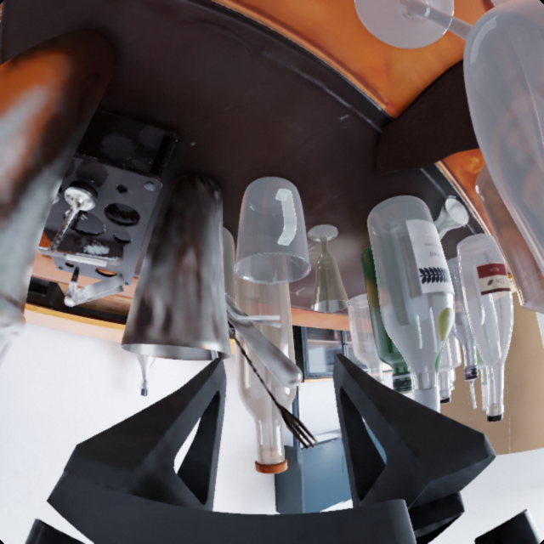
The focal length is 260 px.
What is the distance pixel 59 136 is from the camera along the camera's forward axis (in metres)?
0.075

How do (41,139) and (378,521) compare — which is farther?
(41,139)

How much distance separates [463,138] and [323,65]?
149mm

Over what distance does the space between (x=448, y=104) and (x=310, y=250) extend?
0.934 feet

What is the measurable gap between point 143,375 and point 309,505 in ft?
4.429

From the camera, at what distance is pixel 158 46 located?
0.393 feet

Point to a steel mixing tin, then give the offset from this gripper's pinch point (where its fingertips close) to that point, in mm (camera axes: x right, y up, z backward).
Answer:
(170, 280), offset (-77, 37, -70)

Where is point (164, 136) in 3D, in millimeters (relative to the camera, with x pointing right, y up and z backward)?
(-92, 116, -191)

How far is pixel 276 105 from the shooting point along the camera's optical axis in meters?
0.177

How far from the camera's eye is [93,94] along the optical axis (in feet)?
0.315

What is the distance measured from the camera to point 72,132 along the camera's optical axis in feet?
0.281

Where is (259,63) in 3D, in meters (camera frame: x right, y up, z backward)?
(-0.009, 0.144, -0.142)

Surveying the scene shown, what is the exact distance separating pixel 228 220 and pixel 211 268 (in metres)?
0.134

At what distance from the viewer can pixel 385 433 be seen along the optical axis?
0.053 metres

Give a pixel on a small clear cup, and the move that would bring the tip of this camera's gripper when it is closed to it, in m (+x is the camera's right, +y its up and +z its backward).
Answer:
[271,244], offset (-0.004, 0.065, -0.101)

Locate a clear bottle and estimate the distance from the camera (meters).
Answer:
[484, 289], 0.301 meters

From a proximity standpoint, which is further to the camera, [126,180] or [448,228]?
[448,228]

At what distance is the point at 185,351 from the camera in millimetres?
240

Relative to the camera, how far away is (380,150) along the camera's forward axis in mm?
210

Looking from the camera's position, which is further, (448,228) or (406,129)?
(448,228)
